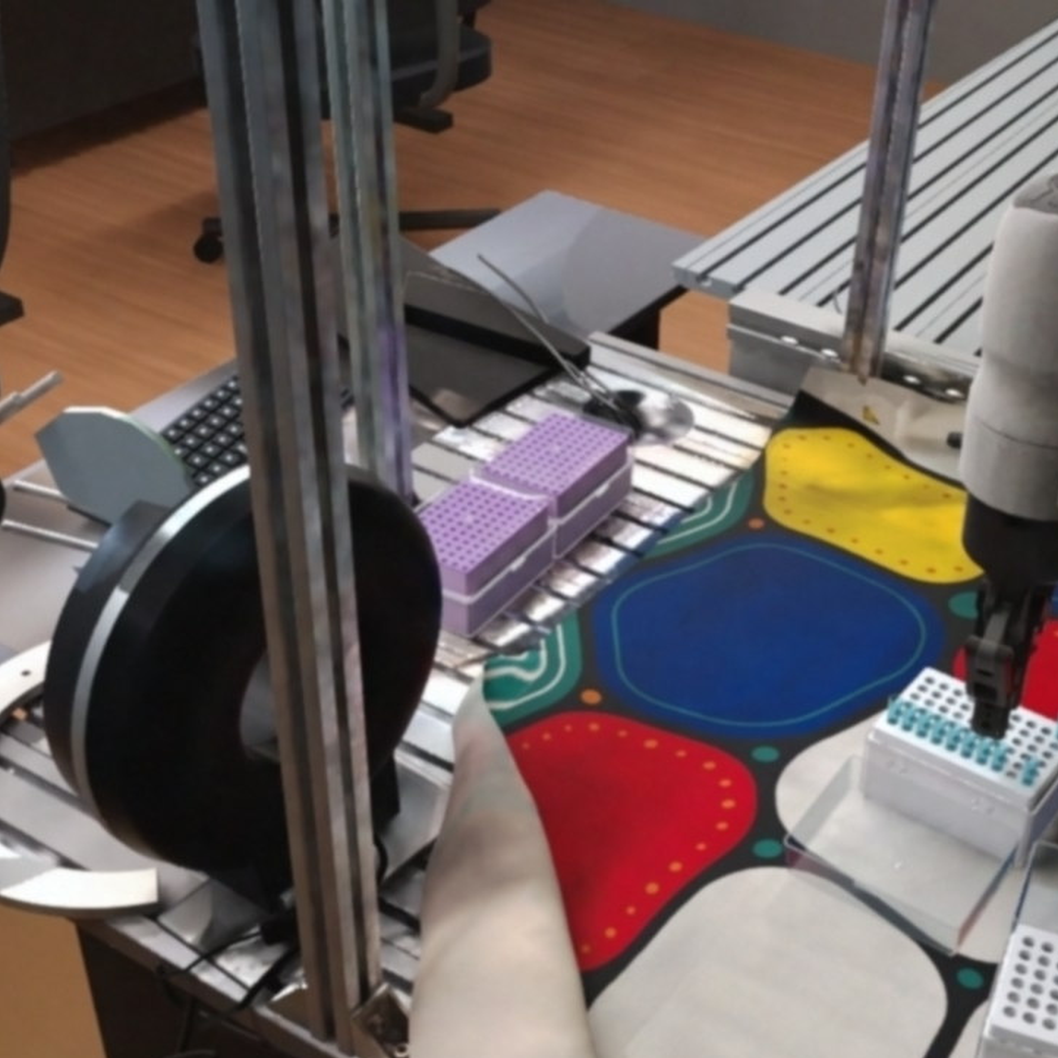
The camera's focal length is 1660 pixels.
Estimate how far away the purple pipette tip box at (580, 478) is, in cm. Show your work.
True size: about 10.0 cm
Edge pixels: (527, 421), (611, 512)
Apparent size = sqrt((611 - 527)^2 + (512 - 421)^2) = 124 px
Depth = focal length * true size / apparent size = 1660 * 10.0 / 124 = 133.9 cm
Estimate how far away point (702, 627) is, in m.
1.24
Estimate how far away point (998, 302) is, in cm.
85.2
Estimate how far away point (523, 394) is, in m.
1.51
